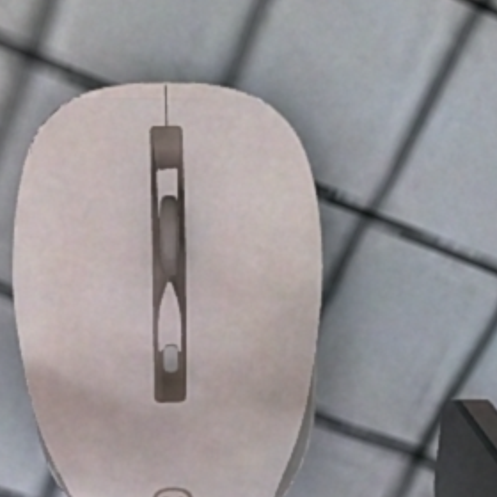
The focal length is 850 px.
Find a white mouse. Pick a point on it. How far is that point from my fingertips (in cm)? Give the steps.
Where the fingertips would meet: at (213, 436), depth: about 15.5 cm
White mouse: at (112, 338), depth: about 15.7 cm
Forward = object depth - fingertip depth = 15.7 - 15.5 = 0.2 cm
Right of the fingertips: about -1.9 cm
Down from the fingertips: about -1.8 cm
Total distance = sqrt(forward^2 + right^2 + down^2) = sqrt(0.2^2 + (-1.9)^2 + (-1.8)^2) = 2.6 cm
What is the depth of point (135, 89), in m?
0.16
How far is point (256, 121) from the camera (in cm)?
16.1
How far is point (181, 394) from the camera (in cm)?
15.9
